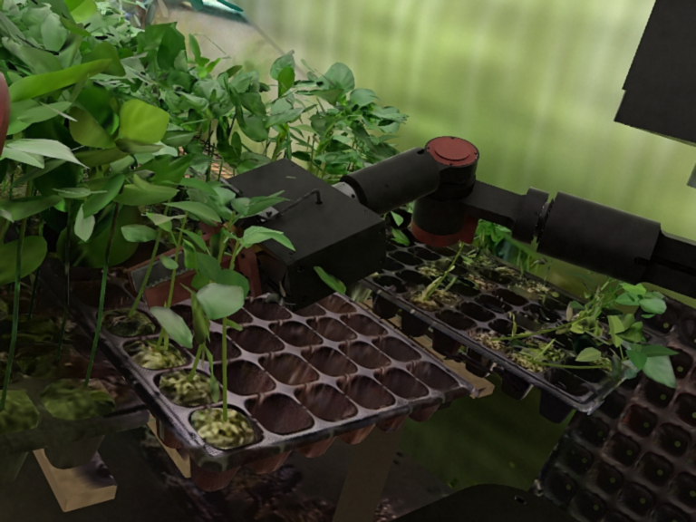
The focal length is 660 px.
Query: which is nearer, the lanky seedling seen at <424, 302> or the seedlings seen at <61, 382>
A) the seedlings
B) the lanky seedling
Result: A)
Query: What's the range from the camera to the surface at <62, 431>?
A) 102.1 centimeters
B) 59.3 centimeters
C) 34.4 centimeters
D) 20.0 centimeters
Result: C)
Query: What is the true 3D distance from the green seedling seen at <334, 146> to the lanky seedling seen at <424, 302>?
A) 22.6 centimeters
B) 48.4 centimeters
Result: A)
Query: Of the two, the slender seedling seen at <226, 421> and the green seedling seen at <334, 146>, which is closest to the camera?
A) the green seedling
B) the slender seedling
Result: B)
